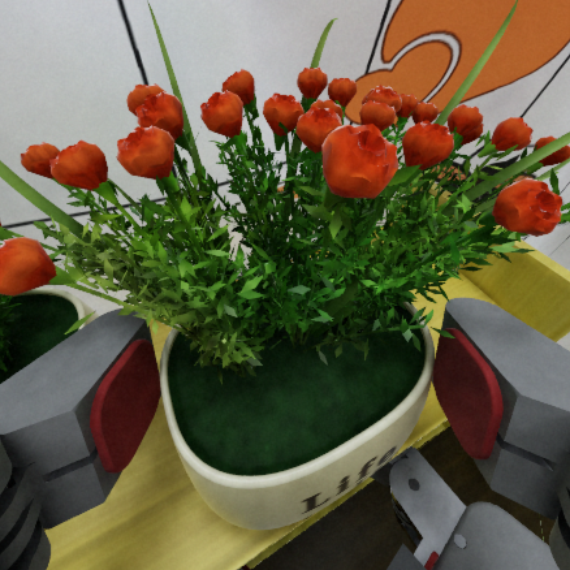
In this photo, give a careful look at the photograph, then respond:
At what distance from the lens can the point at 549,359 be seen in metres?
0.087

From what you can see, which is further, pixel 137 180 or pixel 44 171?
pixel 137 180

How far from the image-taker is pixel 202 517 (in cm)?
15.2

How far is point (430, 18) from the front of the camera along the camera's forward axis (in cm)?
12.6

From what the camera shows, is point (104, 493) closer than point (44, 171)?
No

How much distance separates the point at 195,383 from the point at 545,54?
9.61 inches

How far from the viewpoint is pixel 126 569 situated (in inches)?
5.58

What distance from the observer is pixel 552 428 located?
0.253ft

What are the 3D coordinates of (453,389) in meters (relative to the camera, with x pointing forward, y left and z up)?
(0.104, -0.053, -0.031)

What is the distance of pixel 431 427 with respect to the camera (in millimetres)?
177

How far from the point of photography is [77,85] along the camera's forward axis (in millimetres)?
99

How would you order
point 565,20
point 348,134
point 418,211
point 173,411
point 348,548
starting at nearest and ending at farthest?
point 348,134
point 418,211
point 173,411
point 565,20
point 348,548

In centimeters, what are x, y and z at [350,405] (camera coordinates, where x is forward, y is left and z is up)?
(11.5, -2.3, -4.0)

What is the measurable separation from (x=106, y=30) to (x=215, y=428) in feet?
0.478

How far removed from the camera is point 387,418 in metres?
0.108

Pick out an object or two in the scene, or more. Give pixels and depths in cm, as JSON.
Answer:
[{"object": "red flowered plant", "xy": [241, 387], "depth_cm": 11.5}]

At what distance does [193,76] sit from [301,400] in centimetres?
13.7

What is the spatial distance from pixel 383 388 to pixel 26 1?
18.0 cm
